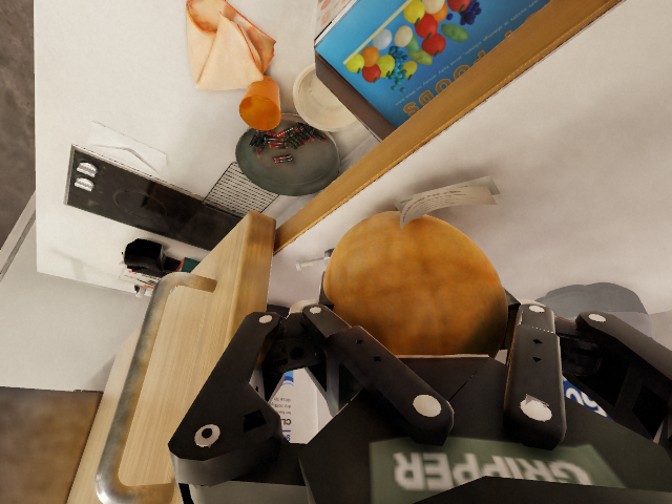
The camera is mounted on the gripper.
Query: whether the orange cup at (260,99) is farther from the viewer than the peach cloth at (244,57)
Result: yep
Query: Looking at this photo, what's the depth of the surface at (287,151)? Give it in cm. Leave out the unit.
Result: 79.5
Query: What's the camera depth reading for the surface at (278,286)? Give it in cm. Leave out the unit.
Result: 24.1
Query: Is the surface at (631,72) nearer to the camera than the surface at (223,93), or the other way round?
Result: surface at (631,72)
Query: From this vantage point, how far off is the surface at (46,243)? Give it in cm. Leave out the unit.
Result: 119.9
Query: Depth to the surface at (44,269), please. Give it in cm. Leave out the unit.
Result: 139.5
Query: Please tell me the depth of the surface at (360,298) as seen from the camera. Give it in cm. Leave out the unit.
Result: 11.9
